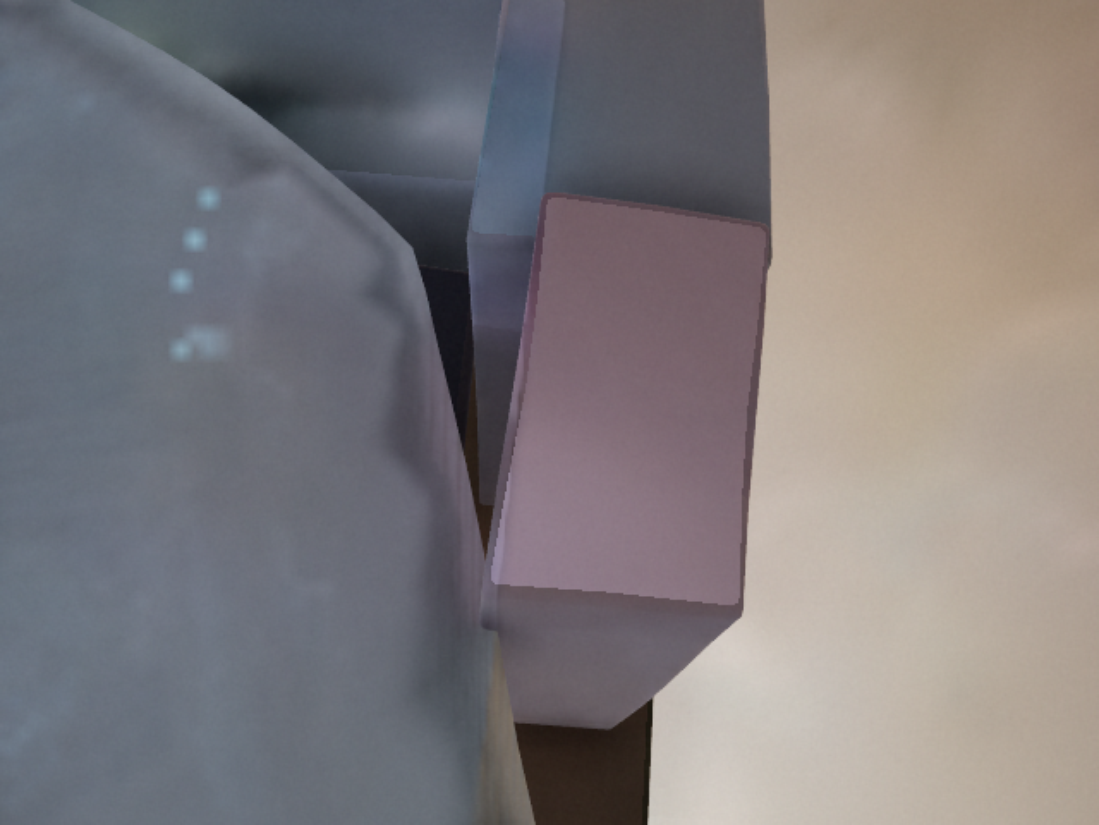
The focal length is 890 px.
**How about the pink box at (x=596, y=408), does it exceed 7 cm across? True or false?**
False

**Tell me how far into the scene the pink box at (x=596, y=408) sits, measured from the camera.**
Approx. 12.8 cm

